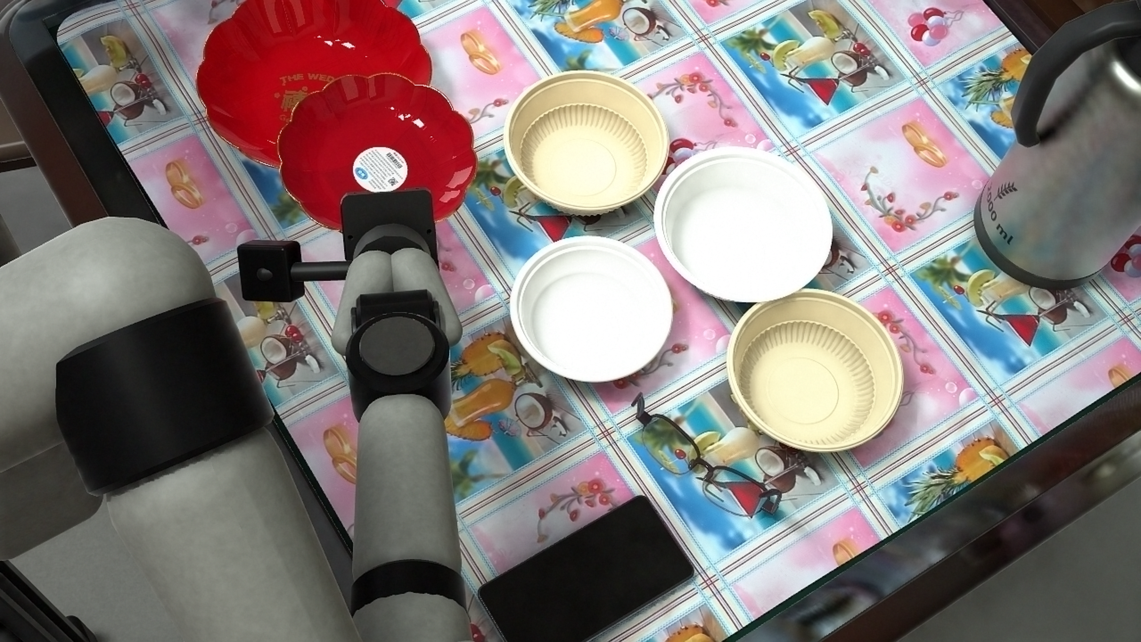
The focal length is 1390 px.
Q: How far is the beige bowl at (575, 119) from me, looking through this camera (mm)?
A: 1284
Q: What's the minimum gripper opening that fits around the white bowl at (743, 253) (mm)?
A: 153
